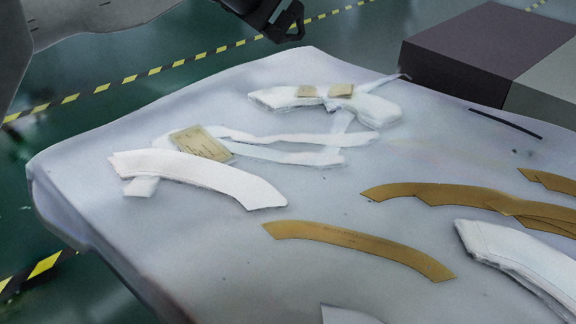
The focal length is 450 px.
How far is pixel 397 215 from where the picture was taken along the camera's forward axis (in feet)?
1.868

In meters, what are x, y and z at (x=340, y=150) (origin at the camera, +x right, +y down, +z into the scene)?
(0.079, -0.017, 0.673)

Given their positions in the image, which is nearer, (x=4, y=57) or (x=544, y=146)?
(x=4, y=57)

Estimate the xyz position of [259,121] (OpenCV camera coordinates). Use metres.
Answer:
(-0.045, -0.065, 0.727)

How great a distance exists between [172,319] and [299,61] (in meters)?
0.589

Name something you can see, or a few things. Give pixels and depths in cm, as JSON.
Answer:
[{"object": "tan printed card", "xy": [199, 142], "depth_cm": 66.8}, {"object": "white curved strip", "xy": [135, 160], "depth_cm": 62.4}, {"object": "white ribbon", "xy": [271, 156], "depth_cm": 65.2}, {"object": "tan curved template", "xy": [301, 226], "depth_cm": 54.5}]

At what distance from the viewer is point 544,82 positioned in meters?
0.904

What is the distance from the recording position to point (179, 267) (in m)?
0.491

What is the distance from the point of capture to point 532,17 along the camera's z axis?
120.8 cm

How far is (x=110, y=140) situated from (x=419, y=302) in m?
0.481

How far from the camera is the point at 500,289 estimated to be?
48.6 centimetres

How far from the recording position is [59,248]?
1.506 m

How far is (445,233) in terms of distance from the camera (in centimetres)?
54.8

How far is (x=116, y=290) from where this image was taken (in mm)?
1389

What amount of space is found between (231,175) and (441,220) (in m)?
0.278

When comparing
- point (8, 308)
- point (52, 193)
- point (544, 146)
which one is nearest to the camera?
point (52, 193)

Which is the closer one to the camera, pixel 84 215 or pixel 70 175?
pixel 84 215

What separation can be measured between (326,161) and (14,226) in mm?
1389
